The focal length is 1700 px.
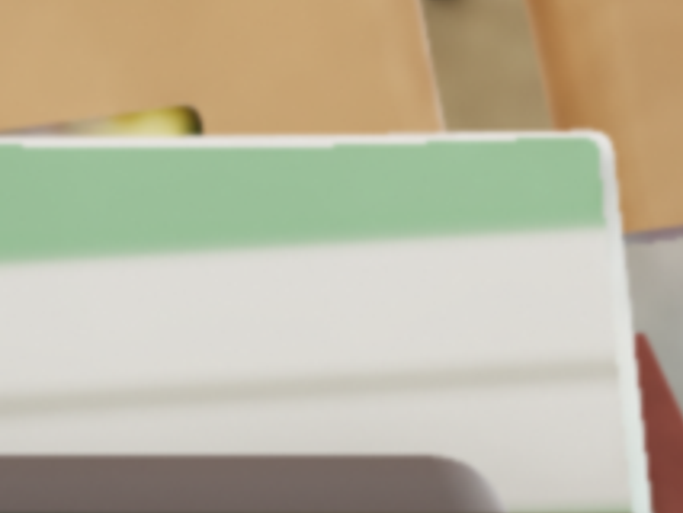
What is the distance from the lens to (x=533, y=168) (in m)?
0.116

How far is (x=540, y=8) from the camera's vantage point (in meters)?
0.761

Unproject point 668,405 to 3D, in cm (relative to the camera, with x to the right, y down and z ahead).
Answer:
(2.5, 1.1, 13.2)

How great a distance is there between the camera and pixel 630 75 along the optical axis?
728 mm

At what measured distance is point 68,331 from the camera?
0.111 metres

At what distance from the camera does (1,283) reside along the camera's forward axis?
11.2 centimetres

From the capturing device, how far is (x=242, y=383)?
4.32 inches

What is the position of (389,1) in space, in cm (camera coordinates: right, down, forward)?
(2.1, -11.2, 74.1)

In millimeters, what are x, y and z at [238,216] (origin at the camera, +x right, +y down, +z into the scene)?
(-7, -3, 114)

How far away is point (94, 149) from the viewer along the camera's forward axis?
0.116m

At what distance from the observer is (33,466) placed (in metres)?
0.061

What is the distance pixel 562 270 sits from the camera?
11.3cm
